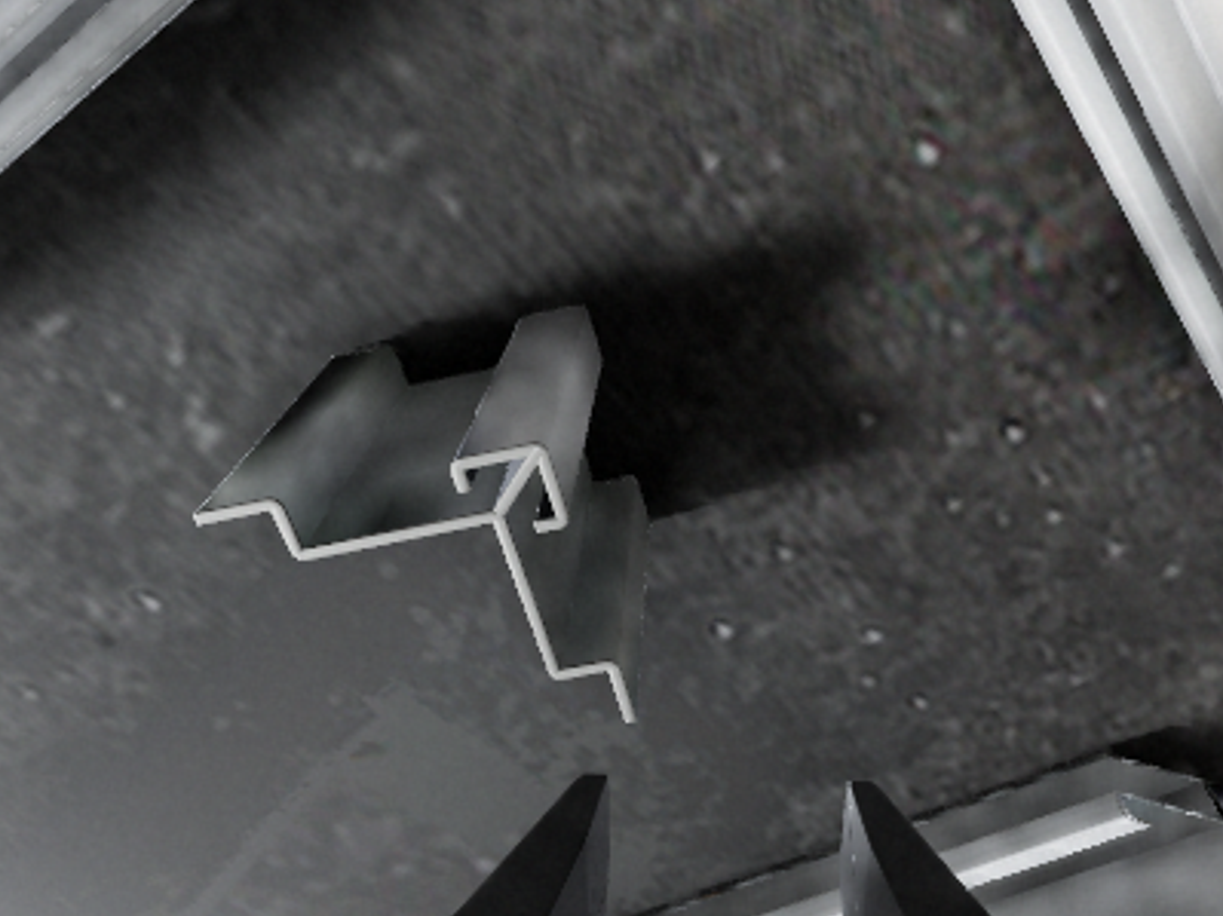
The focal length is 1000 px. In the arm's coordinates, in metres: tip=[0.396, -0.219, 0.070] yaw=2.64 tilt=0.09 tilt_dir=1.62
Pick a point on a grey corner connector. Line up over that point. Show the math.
Grey corner connector: pixel (467, 454)
Where the gripper would land: (711, 450)
Offset right in the picture ≈ -0.034 m
Offset up in the picture ≈ 0.027 m
Picture right, in the arm's axes = (cos(yaw), sin(yaw)) = (cos(2.64), sin(2.64)) = (-0.877, 0.481)
Picture up, in the arm's axes = (-sin(yaw), cos(yaw)) = (-0.481, -0.877)
Move = offset right · picture right + offset up · picture up = -0.034 · (-0.877, 0.481) + 0.027 · (-0.481, -0.877) = (0.017, -0.040) m
New position = tip + move = (0.396, -0.219) + (0.017, -0.040) = (0.413, -0.259) m
Distance to move = √(0.017² + (-0.040)²) = 0.043 m
Lined up already (within 0.02 m)? 0.043 ≥ 0.02, so no
